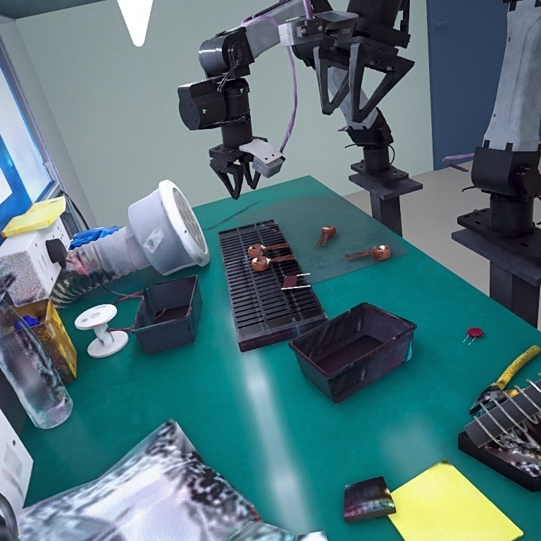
### Determine whether the small dark block at pixel 360,494 is positioned farther from the camera than the black box at pixel 346,357. Reply YES or NO.
NO

### What's the range from the camera to the white fume extractor at pixel 156,238? In m, please. Digits only.
0.898

### Could you estimate how far the spot at 386,54 is from the camera? In m, please. Digits only.
0.483

